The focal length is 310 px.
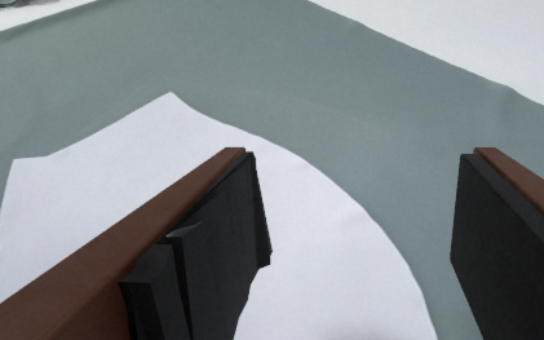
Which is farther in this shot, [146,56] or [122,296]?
[146,56]

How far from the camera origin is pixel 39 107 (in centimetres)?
28.6

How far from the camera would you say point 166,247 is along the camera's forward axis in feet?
0.126

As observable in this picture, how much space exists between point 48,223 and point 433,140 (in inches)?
9.65

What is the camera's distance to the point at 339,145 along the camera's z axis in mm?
214

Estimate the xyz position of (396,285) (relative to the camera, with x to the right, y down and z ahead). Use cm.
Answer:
(6.7, 5.7, 15.6)

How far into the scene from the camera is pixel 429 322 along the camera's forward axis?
144 millimetres

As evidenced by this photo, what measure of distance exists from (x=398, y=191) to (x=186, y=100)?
181 mm

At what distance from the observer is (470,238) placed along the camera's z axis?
50 millimetres

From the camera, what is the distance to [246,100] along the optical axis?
0.255 metres

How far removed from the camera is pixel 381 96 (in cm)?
23.3

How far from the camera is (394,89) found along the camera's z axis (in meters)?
0.235

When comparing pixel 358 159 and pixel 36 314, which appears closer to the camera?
pixel 36 314

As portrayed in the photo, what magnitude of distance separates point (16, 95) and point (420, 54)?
345 mm

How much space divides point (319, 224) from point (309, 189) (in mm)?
24

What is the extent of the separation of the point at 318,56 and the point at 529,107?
0.183m

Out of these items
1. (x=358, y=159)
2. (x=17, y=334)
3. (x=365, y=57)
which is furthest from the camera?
(x=365, y=57)

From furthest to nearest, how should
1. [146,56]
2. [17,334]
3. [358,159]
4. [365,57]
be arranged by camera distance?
[146,56] > [365,57] > [358,159] > [17,334]

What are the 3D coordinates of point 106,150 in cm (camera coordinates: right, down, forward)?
(-10.6, -1.8, 24.5)

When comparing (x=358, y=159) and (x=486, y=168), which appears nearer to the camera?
(x=486, y=168)

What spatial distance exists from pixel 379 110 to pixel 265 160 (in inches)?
3.76

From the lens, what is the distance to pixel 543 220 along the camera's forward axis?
32mm

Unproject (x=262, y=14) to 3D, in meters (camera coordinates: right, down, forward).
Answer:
(-0.004, -0.173, 0.330)
